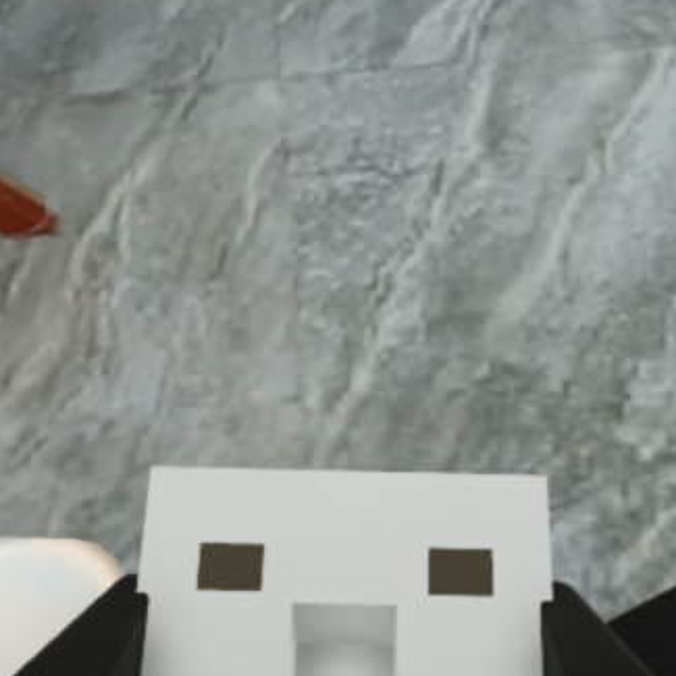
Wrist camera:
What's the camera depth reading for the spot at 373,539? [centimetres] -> 11.1
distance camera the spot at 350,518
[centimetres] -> 11.2
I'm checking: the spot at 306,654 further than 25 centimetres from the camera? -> no
